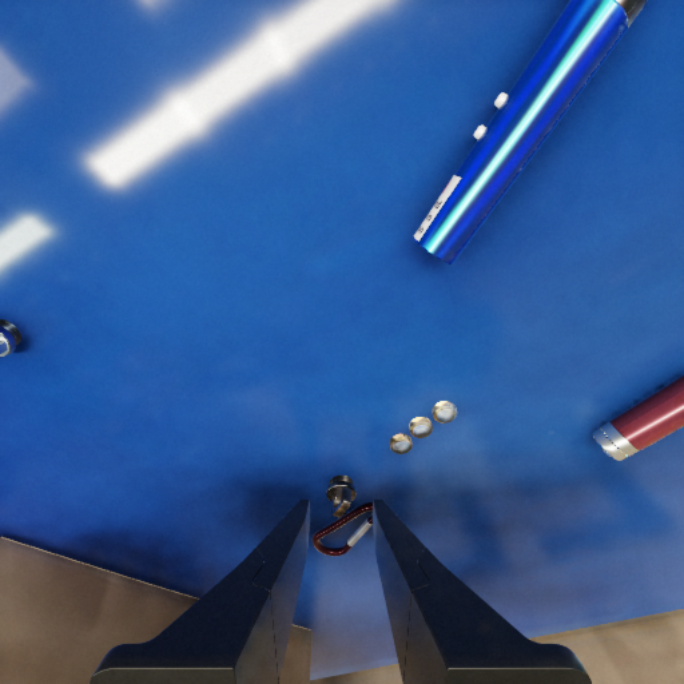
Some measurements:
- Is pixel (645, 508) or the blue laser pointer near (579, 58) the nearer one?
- the blue laser pointer near (579, 58)
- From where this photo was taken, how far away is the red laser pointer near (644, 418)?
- 11.7 cm
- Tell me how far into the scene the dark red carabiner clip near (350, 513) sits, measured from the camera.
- 15.6 cm
